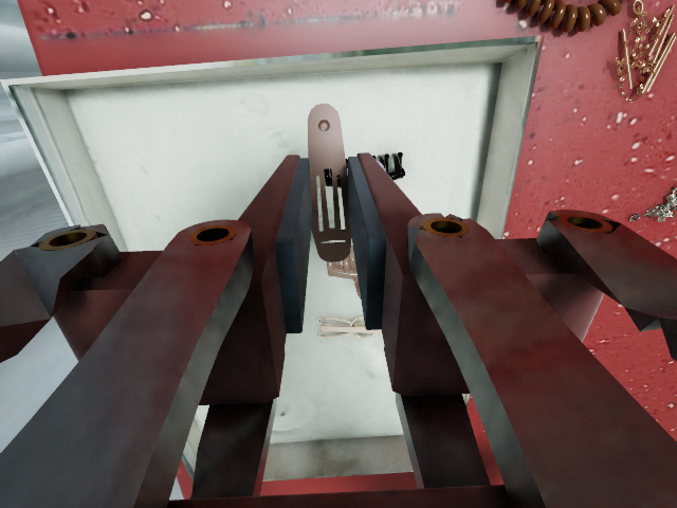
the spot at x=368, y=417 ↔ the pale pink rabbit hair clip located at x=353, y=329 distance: 104 mm
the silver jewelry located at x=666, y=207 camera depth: 198 mm
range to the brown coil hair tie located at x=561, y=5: 143 mm
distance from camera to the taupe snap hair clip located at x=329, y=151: 102 mm
